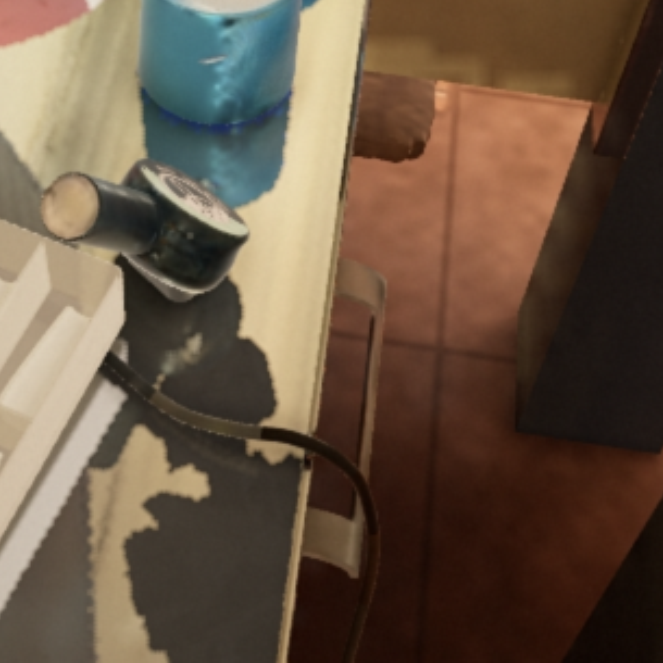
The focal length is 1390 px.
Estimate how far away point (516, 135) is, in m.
1.61
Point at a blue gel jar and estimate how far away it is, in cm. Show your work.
Location: (231, 35)
Edges: (139, 16), (299, 22)
Size in pixels = √((299 − 139)² + (22 − 16)²) = 160 px
True size ≈ 5.5 cm
Distance from the camera = focal length × true size ÷ size in pixels = 1390 × 5.5 ÷ 160 = 47.8 cm
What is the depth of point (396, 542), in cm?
128.0
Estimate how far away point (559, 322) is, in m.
1.21
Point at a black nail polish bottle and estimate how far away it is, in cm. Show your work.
Location: (205, 227)
Edges: (136, 270), (206, 187)
Size in pixels = √((206 − 136)² + (270 − 187)²) = 109 px
True size ≈ 3.5 cm
Distance from the camera = focal length × true size ÷ size in pixels = 1390 × 3.5 ÷ 109 = 44.6 cm
